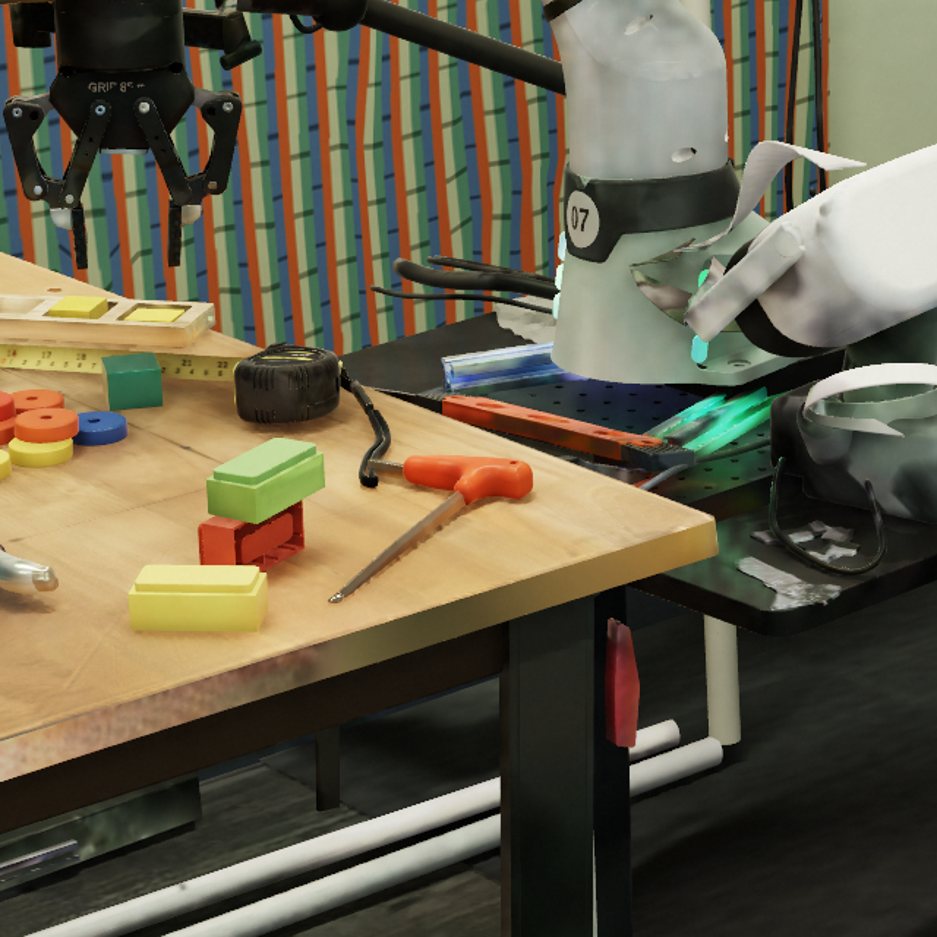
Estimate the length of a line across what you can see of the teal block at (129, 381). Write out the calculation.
Real size ≈ 3.6 cm
Opposite edges: (102, 384), (161, 379)
Size in pixels = √((161 − 102)² + (384 − 379)²) = 59 px
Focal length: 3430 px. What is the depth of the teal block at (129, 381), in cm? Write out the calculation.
Depth = focal length × real size ÷ size in pixels = 3430 × 3.6 ÷ 59 = 209.3 cm
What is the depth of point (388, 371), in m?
2.542
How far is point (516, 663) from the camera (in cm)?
182.2
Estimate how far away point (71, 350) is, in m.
2.099
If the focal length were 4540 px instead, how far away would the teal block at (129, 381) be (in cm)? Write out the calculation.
Depth = focal length × real size ÷ size in pixels = 4540 × 3.6 ÷ 59 = 277.0 cm
